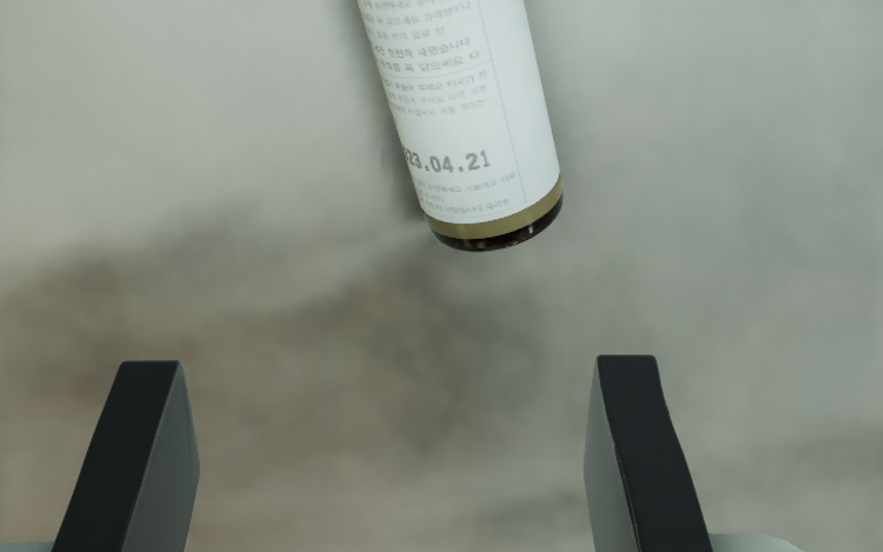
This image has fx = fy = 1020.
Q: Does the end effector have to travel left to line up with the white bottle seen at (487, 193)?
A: nope
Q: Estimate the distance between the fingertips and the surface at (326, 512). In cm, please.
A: 10.5cm
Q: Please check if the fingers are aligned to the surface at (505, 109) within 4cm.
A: yep
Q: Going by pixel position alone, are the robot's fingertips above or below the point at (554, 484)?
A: above
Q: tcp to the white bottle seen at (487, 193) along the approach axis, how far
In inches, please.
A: 1.4in
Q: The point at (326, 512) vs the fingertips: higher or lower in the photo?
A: lower
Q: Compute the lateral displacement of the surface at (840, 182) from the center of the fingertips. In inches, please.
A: 3.1in right
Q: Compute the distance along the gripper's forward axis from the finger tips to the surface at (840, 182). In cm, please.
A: 5.9cm
